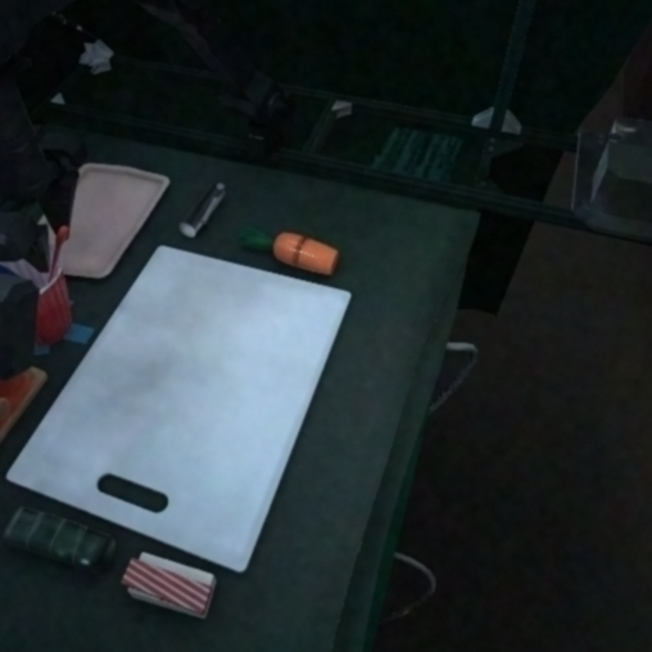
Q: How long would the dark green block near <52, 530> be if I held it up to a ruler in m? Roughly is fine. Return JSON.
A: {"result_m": 0.11}
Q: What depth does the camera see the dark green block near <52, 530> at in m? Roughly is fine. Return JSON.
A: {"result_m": 0.61}
